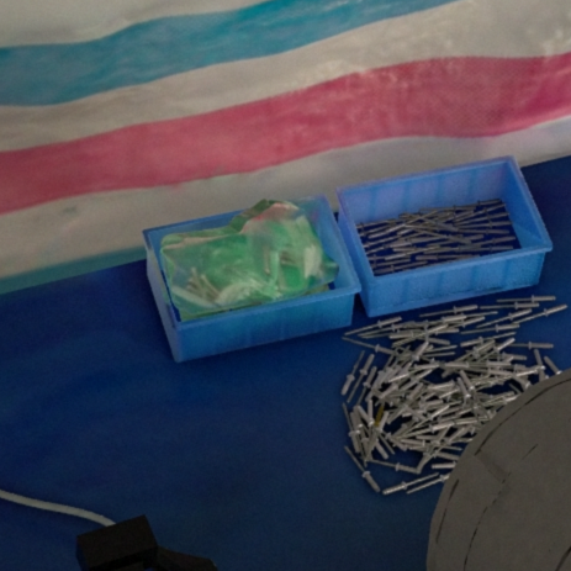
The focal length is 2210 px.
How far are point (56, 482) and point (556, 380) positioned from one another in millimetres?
945

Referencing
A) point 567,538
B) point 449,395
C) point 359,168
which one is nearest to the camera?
point 567,538

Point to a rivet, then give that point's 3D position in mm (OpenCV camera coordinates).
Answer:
(440,412), at (115, 94, 1637)

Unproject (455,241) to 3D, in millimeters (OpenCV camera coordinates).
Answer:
(133, -35, 1735)

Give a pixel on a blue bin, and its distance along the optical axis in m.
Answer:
(488,178), 1.746 m

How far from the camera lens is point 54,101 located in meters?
1.615

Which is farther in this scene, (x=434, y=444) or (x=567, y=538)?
(x=434, y=444)

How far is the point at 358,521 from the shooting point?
159.1 cm

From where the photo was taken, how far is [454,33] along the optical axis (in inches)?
67.63

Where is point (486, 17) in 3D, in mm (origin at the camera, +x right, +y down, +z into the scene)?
(155, -207, 1708)

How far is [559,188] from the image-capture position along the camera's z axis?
1785mm

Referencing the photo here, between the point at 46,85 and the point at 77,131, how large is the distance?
0.079 m

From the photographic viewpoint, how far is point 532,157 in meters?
1.807

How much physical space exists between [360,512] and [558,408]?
926 mm

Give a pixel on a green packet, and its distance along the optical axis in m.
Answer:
[205, 279], 1.644 m

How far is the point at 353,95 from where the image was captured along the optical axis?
5.690ft

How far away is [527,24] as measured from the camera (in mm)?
1709

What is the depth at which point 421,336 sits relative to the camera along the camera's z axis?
168.5 cm

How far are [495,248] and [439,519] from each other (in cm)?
105.3

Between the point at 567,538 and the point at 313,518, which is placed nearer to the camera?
the point at 567,538
